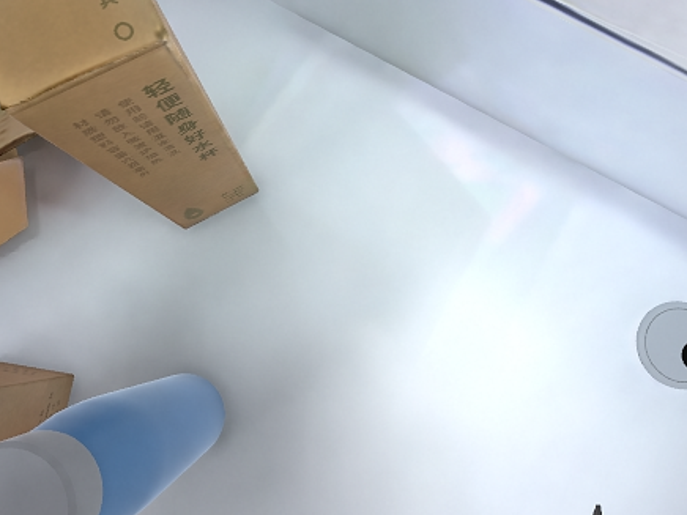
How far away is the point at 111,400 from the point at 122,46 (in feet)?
0.48

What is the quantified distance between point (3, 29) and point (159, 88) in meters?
0.05

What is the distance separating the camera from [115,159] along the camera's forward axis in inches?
9.18

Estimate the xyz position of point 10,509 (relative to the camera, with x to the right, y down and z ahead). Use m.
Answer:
(-0.105, 0.078, 0.161)

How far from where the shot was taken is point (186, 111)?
0.736 ft

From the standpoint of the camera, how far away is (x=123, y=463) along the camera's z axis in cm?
19.8

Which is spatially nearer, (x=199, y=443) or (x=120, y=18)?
(x=120, y=18)

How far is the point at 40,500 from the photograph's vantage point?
161 millimetres

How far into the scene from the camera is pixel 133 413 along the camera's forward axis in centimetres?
22.3

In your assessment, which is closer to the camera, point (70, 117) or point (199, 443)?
point (70, 117)

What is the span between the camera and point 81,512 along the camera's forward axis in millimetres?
166

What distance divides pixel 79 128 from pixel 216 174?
112mm

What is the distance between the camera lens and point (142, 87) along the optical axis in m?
0.19

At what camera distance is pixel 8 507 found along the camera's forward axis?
16.1 centimetres

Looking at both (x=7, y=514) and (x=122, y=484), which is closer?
(x=7, y=514)

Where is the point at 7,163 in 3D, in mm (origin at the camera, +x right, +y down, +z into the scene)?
(-229, -64, 344)

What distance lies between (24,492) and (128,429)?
0.05m
